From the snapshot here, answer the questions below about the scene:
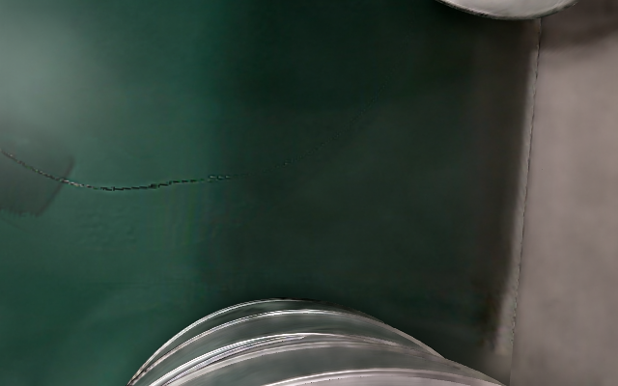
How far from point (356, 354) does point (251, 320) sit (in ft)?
0.440

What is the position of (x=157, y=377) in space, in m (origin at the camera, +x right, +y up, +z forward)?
(-0.064, -0.079, 0.294)

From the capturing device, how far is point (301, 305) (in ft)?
1.279

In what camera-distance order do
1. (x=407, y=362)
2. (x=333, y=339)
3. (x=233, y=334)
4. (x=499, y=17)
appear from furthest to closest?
(x=499, y=17) → (x=233, y=334) → (x=333, y=339) → (x=407, y=362)

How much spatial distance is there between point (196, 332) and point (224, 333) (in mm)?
55

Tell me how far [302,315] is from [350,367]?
0.149 m

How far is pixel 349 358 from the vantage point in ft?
0.704

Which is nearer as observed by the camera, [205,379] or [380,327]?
[205,379]

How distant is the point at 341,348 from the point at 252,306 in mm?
166

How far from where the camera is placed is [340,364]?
20.5 centimetres

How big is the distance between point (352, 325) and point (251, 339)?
0.057 meters

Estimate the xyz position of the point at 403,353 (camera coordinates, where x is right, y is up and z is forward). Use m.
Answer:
(0.032, -0.055, 0.238)

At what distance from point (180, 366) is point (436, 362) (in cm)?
11.3

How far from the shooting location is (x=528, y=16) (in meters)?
0.355

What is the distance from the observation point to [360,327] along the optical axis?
12.95 inches

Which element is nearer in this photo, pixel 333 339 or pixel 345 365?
pixel 345 365

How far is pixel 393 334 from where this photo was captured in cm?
34.6

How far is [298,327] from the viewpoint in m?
0.309

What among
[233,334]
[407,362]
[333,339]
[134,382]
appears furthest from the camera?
[134,382]

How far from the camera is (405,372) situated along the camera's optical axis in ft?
0.604

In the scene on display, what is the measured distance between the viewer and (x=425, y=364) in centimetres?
22.2

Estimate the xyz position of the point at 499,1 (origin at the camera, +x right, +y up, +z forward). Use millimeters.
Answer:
(106, 106, 384)

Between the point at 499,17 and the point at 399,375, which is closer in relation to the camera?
the point at 399,375
